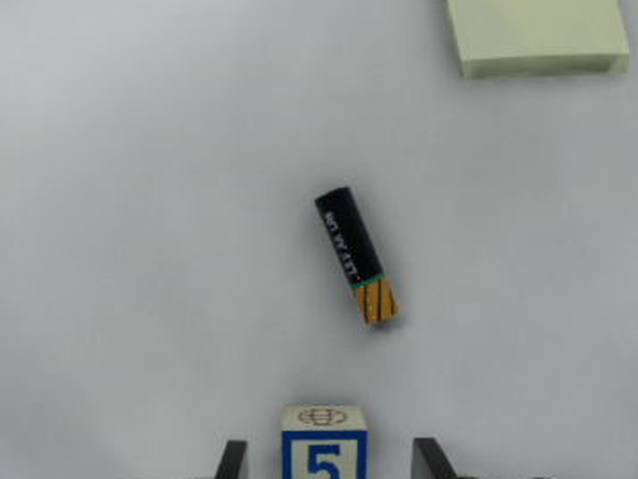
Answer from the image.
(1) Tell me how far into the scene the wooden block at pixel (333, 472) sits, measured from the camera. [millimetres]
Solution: 184 mm
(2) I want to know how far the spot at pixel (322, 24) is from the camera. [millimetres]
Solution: 210 mm
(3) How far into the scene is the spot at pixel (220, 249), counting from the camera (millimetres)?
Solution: 211 mm
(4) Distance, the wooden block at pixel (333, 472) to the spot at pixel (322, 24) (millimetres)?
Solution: 167 mm
